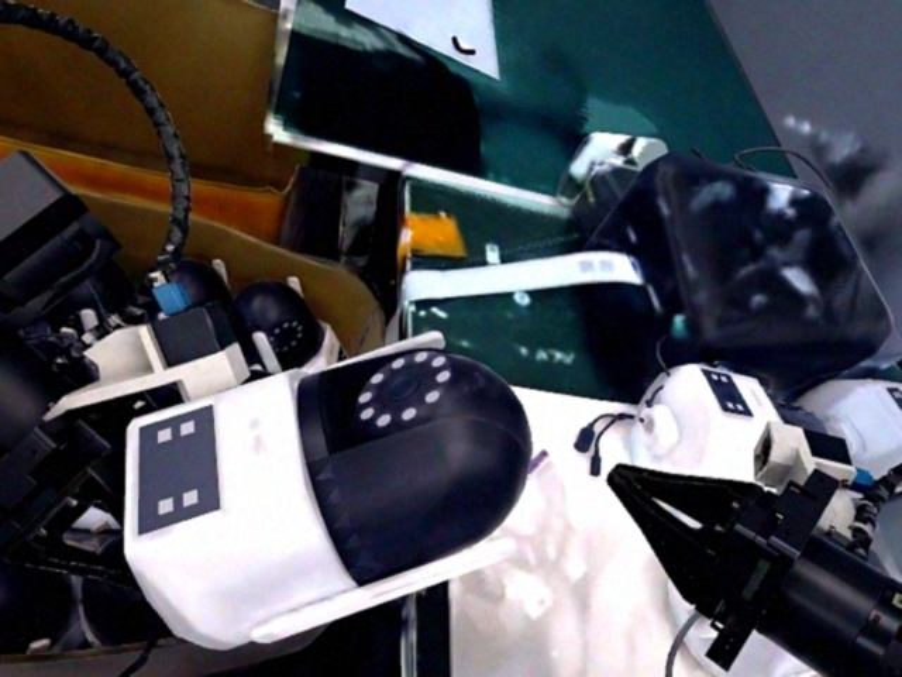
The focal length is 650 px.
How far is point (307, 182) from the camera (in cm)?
111.3
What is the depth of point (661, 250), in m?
0.704
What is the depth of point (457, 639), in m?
0.548
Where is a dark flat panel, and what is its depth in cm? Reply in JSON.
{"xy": [340, 57], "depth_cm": 95.0}
